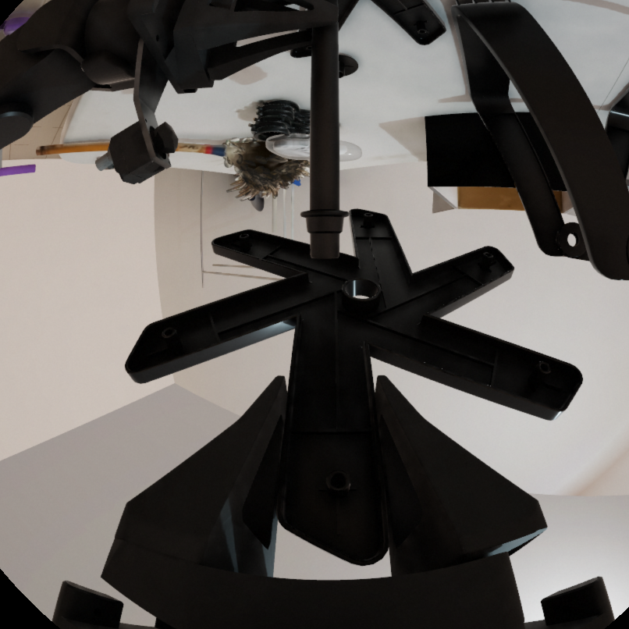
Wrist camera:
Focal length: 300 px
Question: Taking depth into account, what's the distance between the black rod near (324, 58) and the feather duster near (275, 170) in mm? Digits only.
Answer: 451

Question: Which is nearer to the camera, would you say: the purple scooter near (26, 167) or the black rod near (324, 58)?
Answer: black rod

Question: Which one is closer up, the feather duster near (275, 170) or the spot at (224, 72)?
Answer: spot at (224, 72)

